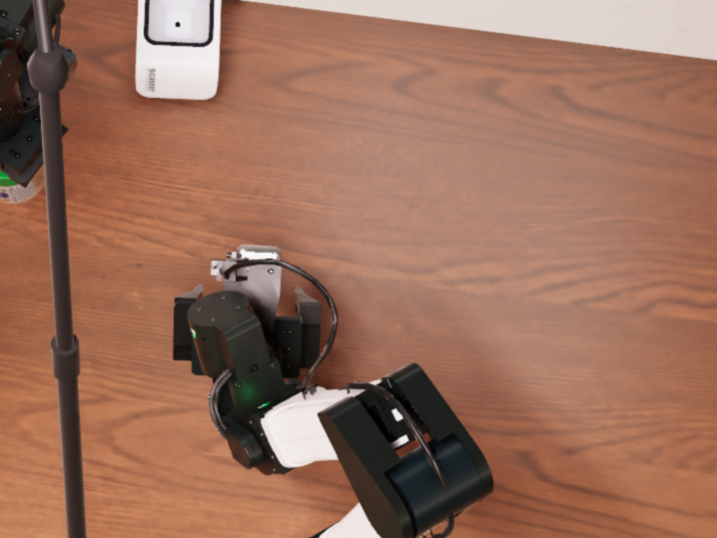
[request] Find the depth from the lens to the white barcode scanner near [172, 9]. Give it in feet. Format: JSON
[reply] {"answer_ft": 9.2}
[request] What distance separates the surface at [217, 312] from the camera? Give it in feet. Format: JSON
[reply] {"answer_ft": 7.7}
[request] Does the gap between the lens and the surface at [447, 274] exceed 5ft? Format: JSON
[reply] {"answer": true}
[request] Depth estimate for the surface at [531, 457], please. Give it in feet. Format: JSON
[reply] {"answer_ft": 8.5}
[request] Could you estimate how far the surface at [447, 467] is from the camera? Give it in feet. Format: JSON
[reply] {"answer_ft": 6.9}
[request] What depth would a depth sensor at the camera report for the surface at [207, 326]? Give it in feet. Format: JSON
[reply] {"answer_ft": 7.6}
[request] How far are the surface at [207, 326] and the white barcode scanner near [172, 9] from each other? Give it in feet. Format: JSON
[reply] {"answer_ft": 1.9}
